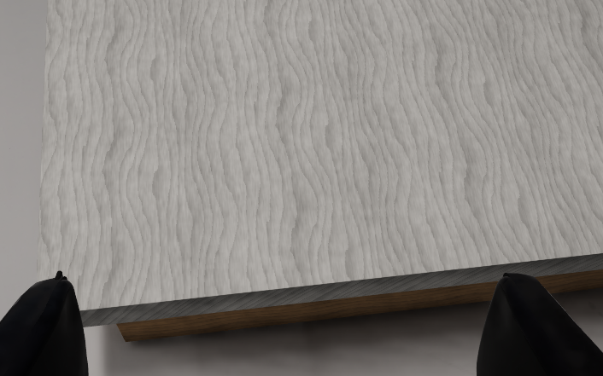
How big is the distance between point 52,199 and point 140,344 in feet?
0.37

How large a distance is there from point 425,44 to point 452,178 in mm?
78

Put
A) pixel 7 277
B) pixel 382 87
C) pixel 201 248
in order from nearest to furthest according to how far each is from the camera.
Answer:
pixel 201 248 < pixel 382 87 < pixel 7 277

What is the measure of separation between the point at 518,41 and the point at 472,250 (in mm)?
122

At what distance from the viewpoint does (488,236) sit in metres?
0.32

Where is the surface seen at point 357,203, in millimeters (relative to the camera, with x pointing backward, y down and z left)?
(-327, 7, -25)

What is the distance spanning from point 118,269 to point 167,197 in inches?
1.54

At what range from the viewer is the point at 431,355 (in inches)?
15.89

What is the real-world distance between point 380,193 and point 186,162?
0.09 meters

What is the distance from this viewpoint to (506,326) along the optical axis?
10.6cm

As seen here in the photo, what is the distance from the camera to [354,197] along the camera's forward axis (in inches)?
12.92

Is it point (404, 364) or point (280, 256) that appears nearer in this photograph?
point (280, 256)

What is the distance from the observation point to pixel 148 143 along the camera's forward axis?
33.7 centimetres

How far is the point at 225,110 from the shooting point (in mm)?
348

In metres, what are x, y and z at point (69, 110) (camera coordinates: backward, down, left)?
(-0.344, -0.037, 0.109)

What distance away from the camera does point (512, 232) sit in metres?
0.32

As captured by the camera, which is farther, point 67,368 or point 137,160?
point 137,160

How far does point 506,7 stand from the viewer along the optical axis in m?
0.39

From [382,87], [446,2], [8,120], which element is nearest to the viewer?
[382,87]

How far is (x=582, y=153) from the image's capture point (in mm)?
345

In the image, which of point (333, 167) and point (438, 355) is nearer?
point (333, 167)

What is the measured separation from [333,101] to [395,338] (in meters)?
0.14

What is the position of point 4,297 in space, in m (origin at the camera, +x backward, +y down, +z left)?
(-0.407, 0.061, 0.166)
